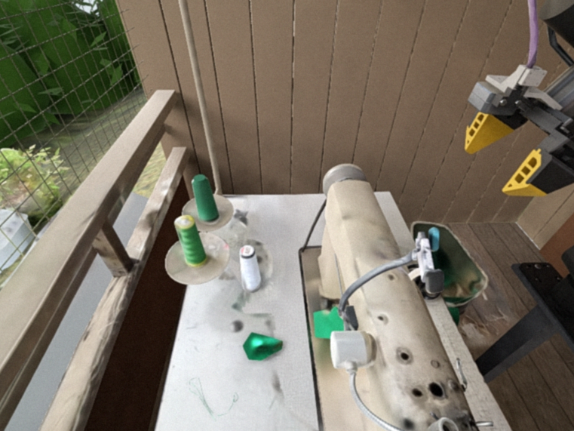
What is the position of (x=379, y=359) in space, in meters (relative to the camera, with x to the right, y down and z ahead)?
(0.102, 0.158, 0.318)

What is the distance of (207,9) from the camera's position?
1058mm

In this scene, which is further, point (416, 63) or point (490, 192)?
point (490, 192)

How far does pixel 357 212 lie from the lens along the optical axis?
18.87 inches

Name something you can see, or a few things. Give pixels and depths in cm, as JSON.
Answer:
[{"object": "green thread cone", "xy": [207, 209], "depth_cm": 63.5}, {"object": "white thread cone", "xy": [248, 271], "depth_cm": 57.3}, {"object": "green offcut", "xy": [258, 341], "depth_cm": 53.5}, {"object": "green thread spool", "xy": [183, 229], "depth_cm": 50.4}, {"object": "white machine lamp", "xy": [360, 343], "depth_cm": 32.7}]

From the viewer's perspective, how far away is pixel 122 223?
162.6 centimetres

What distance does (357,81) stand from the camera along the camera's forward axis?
1.241 metres

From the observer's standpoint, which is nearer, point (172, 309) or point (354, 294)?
point (354, 294)

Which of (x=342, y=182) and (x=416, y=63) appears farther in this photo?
(x=416, y=63)

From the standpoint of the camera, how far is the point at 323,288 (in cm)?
62.4

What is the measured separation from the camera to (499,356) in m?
0.733

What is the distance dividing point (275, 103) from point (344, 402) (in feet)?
3.808

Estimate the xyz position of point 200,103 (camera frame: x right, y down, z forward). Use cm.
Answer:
(-18.5, -24.0, 62.0)

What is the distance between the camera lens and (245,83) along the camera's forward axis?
123.5 cm

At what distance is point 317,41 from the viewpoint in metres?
1.136

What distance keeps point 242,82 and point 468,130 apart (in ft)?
3.324

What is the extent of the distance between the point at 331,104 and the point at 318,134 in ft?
0.503

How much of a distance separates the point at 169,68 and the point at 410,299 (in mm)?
1258
